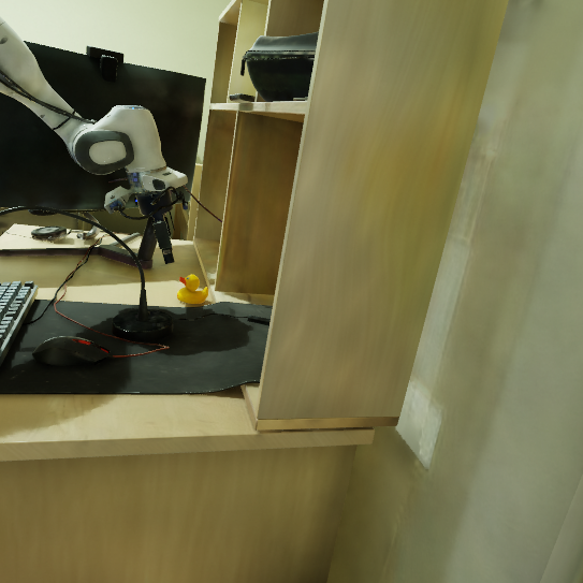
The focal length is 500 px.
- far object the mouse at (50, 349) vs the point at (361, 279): The mouse at (50, 349)
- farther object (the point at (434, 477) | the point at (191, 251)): The point at (191, 251)
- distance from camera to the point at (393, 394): 33 inches
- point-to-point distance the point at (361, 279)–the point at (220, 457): 14 inches
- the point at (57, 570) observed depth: 31 inches
